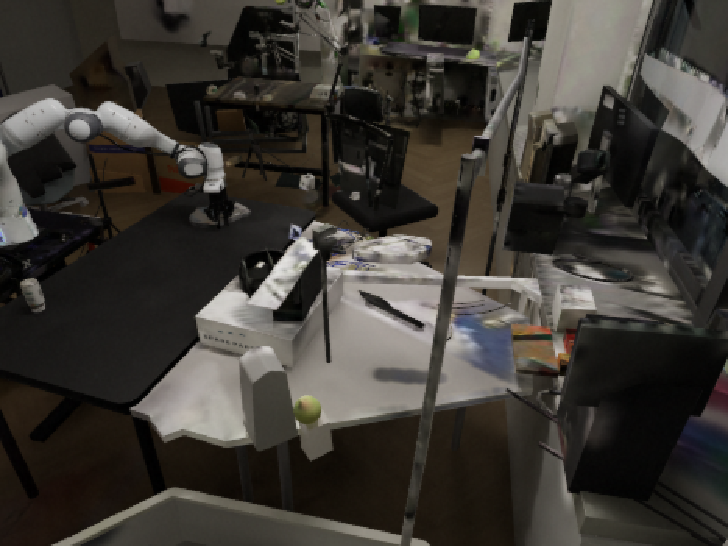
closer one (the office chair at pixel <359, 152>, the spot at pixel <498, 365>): spot at pixel <498, 365>
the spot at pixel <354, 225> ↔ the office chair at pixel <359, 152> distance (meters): 1.0
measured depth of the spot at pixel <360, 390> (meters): 1.5
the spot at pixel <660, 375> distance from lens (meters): 1.0
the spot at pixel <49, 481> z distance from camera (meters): 2.1
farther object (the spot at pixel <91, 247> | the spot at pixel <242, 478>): spot at pixel <91, 247>
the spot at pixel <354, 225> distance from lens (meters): 4.0
